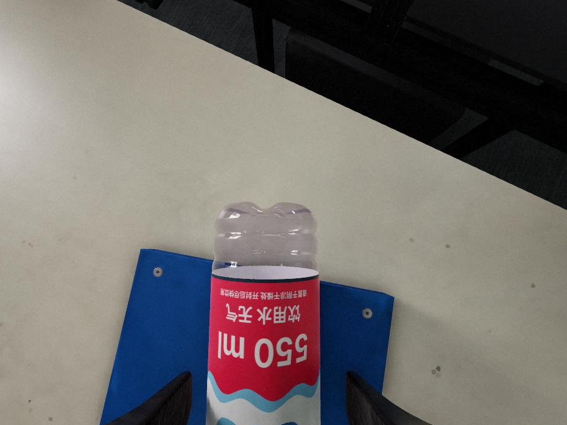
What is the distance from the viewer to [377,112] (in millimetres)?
561

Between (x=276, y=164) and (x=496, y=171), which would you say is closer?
(x=276, y=164)

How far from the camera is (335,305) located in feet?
0.562

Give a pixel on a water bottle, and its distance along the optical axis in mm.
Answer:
(284, 383), 109 mm

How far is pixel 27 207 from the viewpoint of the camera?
0.203 m

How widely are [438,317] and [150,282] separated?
0.220m

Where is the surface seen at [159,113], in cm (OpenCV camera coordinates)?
(-11.4, -9.1, 21.9)

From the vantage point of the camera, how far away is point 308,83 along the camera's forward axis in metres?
0.590

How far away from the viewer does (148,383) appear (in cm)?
16.5

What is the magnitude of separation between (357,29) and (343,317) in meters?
0.302

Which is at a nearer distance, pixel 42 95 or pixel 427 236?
pixel 427 236

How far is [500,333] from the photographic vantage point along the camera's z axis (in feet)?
0.620

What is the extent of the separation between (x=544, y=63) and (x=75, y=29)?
1.485 feet

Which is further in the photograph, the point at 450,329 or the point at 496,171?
the point at 496,171

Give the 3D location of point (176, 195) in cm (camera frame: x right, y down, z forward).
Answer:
(-9.2, -1.5, 20.6)

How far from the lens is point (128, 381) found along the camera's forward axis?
0.543ft

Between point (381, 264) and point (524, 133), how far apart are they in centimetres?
25.2

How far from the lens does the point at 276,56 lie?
42.82 inches
